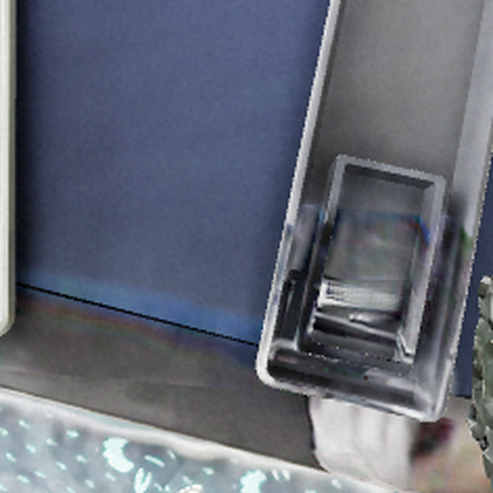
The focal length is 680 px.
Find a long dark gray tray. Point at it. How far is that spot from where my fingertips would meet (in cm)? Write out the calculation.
Where the fingertips would meet: at (205, 330), depth ≈ 8.5 cm
Long dark gray tray: at (391, 232), depth ≈ 18.2 cm
Ahead = object depth - fingertip depth = 18.2 - 8.5 = 9.7 cm
Right of the fingertips ≈ 5.4 cm
Down from the fingertips ≈ -1.4 cm
Distance = √(ahead² + right² + down²) = √(9.7² + 5.4² + (-1.4)²) = 11.2 cm
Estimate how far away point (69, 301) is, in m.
0.18
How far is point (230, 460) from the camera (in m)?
0.28
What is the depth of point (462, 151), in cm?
18.5
